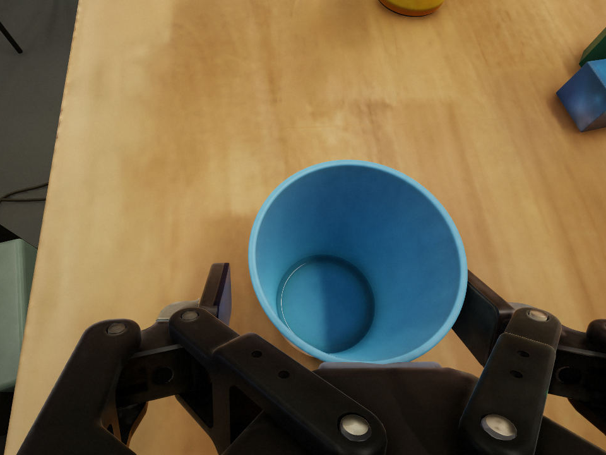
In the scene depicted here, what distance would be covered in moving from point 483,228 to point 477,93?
107 mm

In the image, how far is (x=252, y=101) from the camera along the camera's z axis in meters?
0.268

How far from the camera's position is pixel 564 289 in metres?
0.234

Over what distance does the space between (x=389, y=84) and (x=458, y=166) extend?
78 millimetres

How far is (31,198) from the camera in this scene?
1.011m

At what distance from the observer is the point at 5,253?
543 mm

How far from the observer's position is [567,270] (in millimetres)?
239

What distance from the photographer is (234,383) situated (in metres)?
0.085

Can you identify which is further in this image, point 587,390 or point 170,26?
point 170,26

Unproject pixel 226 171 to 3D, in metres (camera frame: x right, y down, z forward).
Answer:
(-0.048, -0.035, 0.244)

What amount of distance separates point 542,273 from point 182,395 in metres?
0.217

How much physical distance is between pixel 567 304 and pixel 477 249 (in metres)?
0.056

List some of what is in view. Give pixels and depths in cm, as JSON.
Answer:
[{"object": "blue cup", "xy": [369, 254], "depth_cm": 20.3}, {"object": "blue cube", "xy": [603, 93], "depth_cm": 26.2}]

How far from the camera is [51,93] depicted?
3.768 feet

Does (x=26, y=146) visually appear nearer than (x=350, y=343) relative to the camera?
No

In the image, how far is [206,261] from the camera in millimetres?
219

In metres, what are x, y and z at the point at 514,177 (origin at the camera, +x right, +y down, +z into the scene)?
(0.137, -0.033, 0.263)

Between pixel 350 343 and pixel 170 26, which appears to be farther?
pixel 170 26
